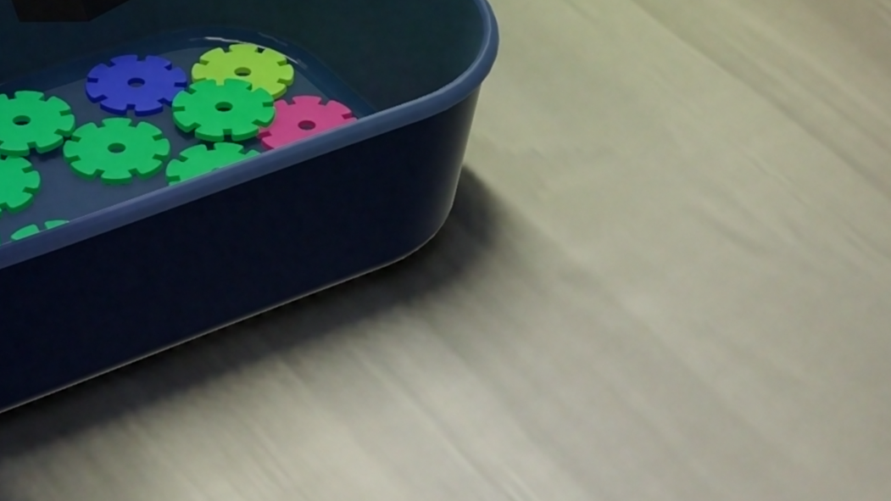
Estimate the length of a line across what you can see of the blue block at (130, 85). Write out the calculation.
True size ≈ 3.3 cm
Endpoints: (84, 85), (187, 85)
Apparent size = 187 − 84 = 103 px
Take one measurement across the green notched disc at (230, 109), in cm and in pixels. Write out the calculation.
True size ≈ 3.2 cm
Endpoints: (174, 112), (273, 107)
Apparent size = √((273 − 174)² + (112 − 107)²) = 99 px
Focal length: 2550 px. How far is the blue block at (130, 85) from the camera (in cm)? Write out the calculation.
Distance from the camera = focal length × true size ÷ apparent size = 2550 × 3.3 ÷ 103 = 81.7 cm
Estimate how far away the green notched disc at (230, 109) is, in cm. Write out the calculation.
Distance from the camera = focal length × true size ÷ apparent size = 2550 × 3.2 ÷ 99 = 82.4 cm
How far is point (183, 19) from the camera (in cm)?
84.4
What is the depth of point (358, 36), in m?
0.811
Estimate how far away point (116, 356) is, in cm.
70.6
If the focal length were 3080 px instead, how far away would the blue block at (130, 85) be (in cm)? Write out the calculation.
Distance from the camera = focal length × true size ÷ apparent size = 3080 × 3.3 ÷ 103 = 98.7 cm
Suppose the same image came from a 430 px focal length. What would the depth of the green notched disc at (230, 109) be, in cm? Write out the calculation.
Distance from the camera = focal length × true size ÷ apparent size = 430 × 3.2 ÷ 99 = 13.9 cm
